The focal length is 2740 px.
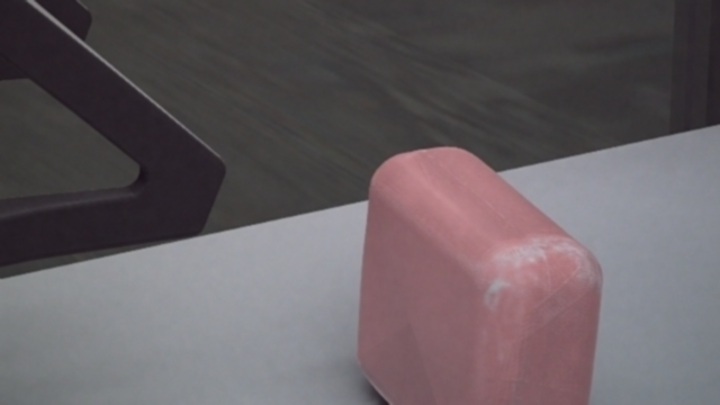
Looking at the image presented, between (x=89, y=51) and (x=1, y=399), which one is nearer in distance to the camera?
(x=89, y=51)

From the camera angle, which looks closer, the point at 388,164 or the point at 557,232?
the point at 557,232

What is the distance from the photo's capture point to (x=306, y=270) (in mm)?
712

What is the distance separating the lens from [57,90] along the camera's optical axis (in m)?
0.466

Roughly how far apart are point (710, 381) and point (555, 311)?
0.090 m

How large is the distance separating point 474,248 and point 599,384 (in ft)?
0.276

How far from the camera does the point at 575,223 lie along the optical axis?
0.744 m

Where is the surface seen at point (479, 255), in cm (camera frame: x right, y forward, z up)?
(2.5, 57.3, -1.1)

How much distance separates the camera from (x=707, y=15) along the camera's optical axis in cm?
185.6

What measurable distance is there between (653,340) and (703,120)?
1225 millimetres

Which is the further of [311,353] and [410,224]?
[311,353]

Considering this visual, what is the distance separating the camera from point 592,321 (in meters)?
0.577

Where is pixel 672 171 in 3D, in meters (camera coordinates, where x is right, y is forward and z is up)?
(0.089, 0.782, 0.009)

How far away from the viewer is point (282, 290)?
0.700 metres

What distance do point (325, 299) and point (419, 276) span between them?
98 millimetres

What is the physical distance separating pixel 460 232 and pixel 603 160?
213mm

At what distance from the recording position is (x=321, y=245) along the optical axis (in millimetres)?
728

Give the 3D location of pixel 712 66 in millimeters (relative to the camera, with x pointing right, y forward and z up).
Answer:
(240, 1867, 92)

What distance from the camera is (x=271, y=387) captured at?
0.645 m

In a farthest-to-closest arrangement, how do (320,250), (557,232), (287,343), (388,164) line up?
(320,250)
(287,343)
(388,164)
(557,232)

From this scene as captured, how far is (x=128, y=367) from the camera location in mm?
655

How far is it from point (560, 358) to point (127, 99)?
0.140 meters

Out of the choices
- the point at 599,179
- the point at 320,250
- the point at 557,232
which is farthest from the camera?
the point at 599,179
